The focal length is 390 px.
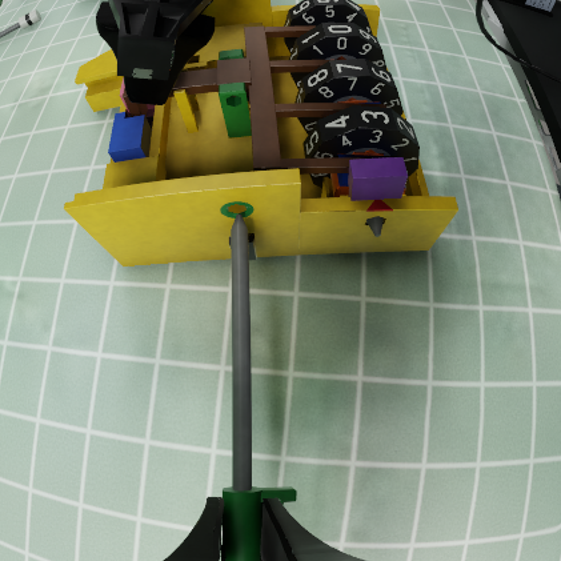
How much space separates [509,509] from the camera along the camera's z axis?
185 mm

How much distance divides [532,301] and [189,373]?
0.737 feet

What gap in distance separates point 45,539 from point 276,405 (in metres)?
0.174

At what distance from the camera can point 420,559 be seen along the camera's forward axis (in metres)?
0.178

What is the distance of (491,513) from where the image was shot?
18.5 cm

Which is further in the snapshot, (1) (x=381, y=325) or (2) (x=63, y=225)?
(2) (x=63, y=225)

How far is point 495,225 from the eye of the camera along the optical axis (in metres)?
0.246

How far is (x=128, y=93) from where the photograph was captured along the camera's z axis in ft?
0.660

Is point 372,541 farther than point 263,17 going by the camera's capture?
No

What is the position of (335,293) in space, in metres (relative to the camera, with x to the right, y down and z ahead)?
(0.032, 0.008, 0.232)

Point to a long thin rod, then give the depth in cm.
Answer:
(247,527), 13.1 cm

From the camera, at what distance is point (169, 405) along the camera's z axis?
211 mm

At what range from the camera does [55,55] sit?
1.080ft

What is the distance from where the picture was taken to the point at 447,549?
0.587ft

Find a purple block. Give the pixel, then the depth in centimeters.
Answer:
(379, 179), 17.4 centimeters

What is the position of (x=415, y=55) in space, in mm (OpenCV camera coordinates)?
(127, -201, 304)

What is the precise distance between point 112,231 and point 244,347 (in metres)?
0.097

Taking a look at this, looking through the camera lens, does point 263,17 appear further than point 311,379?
Yes

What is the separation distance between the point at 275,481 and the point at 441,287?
0.150 meters

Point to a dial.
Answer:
[340,139]
